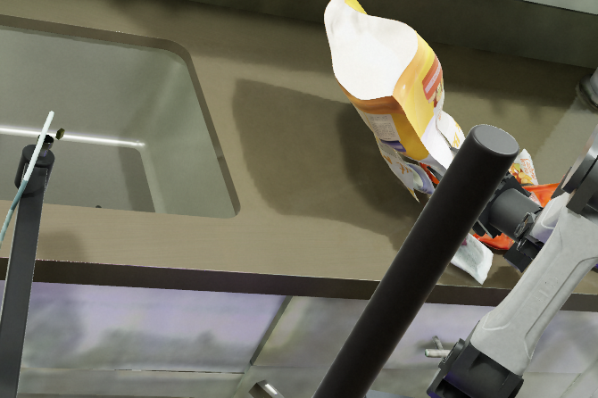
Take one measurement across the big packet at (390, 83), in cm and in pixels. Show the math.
Actual size ≈ 12.6 cm
Edges: (353, 106), (436, 55)
Size in pixels = √((436 - 353)² + (106 - 55)²) = 97 px
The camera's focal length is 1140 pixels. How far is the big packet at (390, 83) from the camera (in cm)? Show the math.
Depth = focal length × actual size / size in pixels = 1140 × 12.6 / 97 = 148.1 cm
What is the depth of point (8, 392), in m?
0.902
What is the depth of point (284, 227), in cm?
153.2
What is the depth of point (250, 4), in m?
1.921
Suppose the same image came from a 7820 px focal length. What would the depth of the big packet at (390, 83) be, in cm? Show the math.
Depth = focal length × actual size / size in pixels = 7820 × 12.6 / 97 = 1015.8 cm
